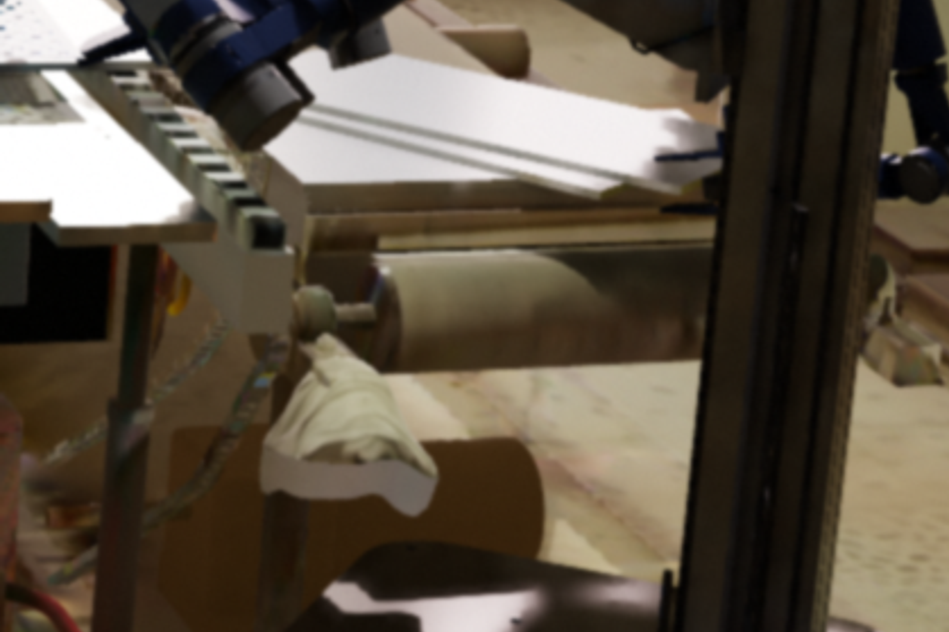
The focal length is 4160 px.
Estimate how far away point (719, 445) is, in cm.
377.7
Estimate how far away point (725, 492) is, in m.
3.786
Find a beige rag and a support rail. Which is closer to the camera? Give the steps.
Beige rag: pixel (300, 451), depth ~ 389.0 cm
Support rail: pixel (225, 266), depth ~ 340.1 cm
Comparison: 340.1 < 389.0
Answer: support rail
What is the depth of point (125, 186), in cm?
338.5
